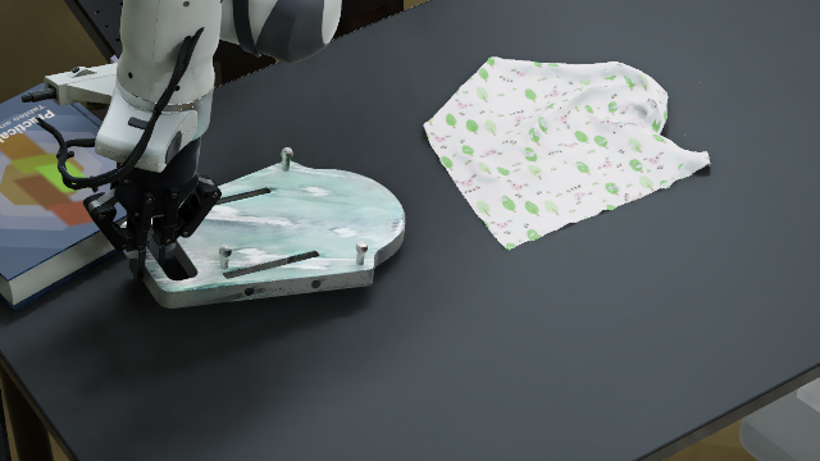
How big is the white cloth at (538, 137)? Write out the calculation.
Real size ≈ 25.2 cm
Endpoints: (449, 174), (663, 88)
Apparent size = √((663 − 449)² + (174 − 88)²) = 231 px
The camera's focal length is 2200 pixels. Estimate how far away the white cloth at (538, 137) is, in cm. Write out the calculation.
Distance from the camera = focal length × real size ÷ apparent size = 2200 × 25.2 ÷ 231 = 240.0 cm
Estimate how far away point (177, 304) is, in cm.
208.1
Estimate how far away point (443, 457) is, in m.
1.99
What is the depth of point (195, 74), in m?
1.94
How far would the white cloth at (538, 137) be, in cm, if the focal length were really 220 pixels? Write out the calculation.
Distance from the camera = focal length × real size ÷ apparent size = 220 × 25.2 ÷ 231 = 24.0 cm
